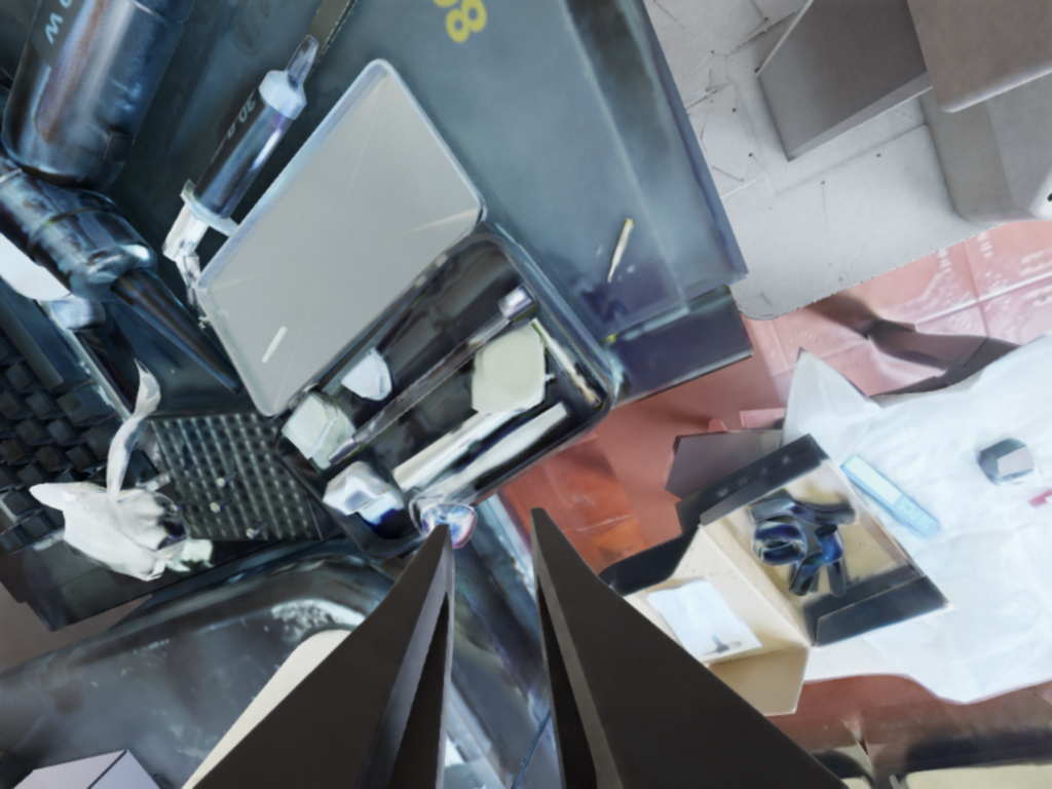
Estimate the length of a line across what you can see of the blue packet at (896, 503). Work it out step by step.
Actual size: about 12.1 cm
Edge pixels: (844, 460), (932, 533)
Size in pixels = sqrt((932 - 844)^2 + (533 - 460)^2) = 114 px
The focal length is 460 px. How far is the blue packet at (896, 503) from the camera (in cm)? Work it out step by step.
Distance from the camera = focal length * actual size / size in pixels = 460 * 12.1 / 114 = 48.8 cm
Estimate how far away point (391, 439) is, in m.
0.227
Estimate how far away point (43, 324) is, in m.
0.273
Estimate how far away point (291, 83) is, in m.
0.203
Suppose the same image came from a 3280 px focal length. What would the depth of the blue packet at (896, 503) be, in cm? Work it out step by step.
Distance from the camera = focal length * actual size / size in pixels = 3280 * 12.1 / 114 = 348.1 cm
